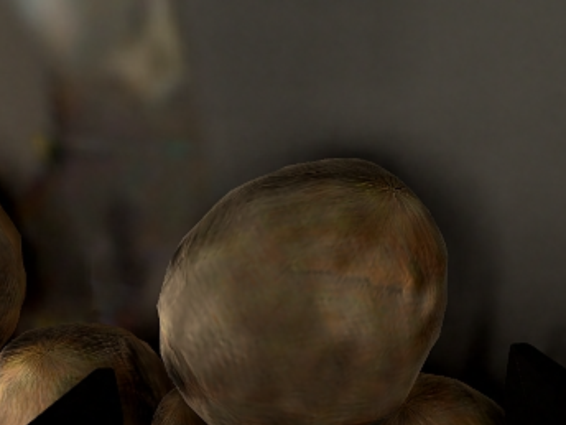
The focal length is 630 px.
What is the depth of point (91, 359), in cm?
12.7
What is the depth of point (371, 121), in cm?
11.3
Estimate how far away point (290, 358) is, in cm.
9.0
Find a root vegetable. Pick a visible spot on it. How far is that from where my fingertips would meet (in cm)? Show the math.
Where the fingertips would meet: pixel (310, 382), depth ≈ 10.9 cm
Root vegetable: pixel (300, 266), depth ≈ 9.0 cm
Forward = object depth − fingertip depth = 9.0 − 10.9 = -1.9 cm
Right of the fingertips ≈ -0.2 cm
Down from the fingertips ≈ -2.4 cm
Distance = √(forward² + right² + down²) = √((-1.9)² + (-0.2)² + (-2.4)²) = 3.1 cm
